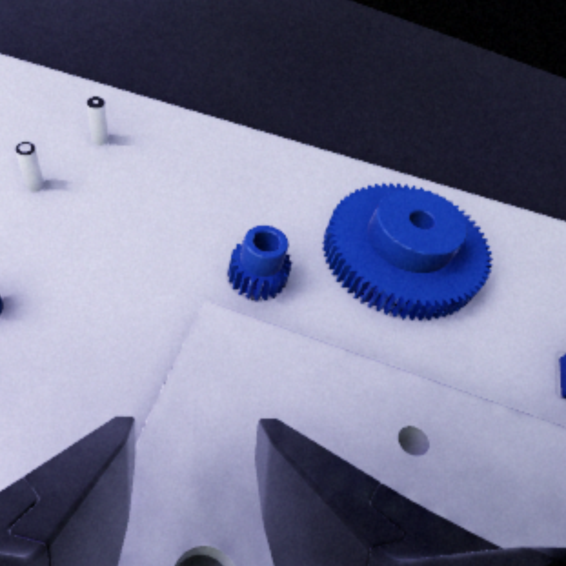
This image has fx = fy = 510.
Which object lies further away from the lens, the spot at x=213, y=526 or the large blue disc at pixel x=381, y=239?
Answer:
large blue disc at pixel x=381, y=239
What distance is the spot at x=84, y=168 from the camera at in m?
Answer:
0.216
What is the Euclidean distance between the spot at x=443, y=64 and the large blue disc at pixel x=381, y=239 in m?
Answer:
0.175
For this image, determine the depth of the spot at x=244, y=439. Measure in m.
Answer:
0.142
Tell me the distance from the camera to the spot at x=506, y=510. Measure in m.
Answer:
0.147
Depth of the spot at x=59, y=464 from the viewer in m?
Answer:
0.069
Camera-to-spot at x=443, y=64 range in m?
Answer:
0.329
